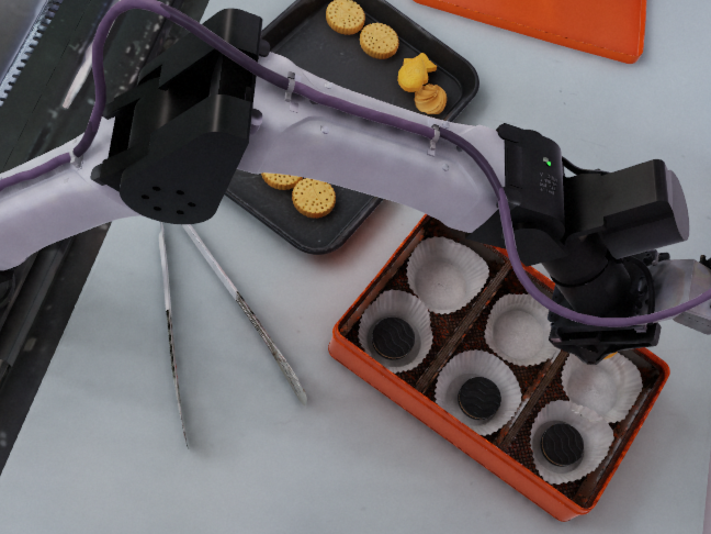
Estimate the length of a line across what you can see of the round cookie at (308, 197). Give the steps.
Physical span: about 4.8 cm
Edges: (292, 194), (334, 203)
Span in the image = sqrt((334 - 292)^2 + (203 - 194)^2) = 43 px
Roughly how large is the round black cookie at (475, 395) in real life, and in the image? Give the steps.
Physical span: about 4.6 cm
Edges: (464, 383), (494, 414)
Span in the image = sqrt((494 - 464)^2 + (414 - 383)^2) = 43 px
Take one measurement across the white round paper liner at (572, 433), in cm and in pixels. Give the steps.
Physical span: about 9.2 cm
Edges: (541, 475), (590, 409)
Span in the image = sqrt((590 - 541)^2 + (475 - 409)^2) = 82 px
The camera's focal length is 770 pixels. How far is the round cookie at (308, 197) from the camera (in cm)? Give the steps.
Distance from the camera = focal length * physical span / span in the image = 770 * 4.8 / 43 = 86.0 cm
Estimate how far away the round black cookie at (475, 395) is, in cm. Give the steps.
Distance from the camera = focal length * physical span / span in the image = 770 * 4.6 / 43 = 82.4 cm
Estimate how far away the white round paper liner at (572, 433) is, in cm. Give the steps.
Distance from the camera = focal length * physical span / span in the image = 770 * 9.2 / 82 = 86.4 cm
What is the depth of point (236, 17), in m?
0.473
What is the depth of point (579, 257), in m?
0.620
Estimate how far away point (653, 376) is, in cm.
85.5
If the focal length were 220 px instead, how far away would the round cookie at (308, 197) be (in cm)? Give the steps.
Distance from the camera = focal length * physical span / span in the image = 220 * 4.8 / 43 = 24.6 cm
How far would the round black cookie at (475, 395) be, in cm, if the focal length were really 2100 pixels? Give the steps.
Distance from the camera = focal length * physical span / span in the image = 2100 * 4.6 / 43 = 224.7 cm
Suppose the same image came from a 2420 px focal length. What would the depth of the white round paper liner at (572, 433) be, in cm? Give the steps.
Distance from the camera = focal length * physical span / span in the image = 2420 * 9.2 / 82 = 271.5 cm
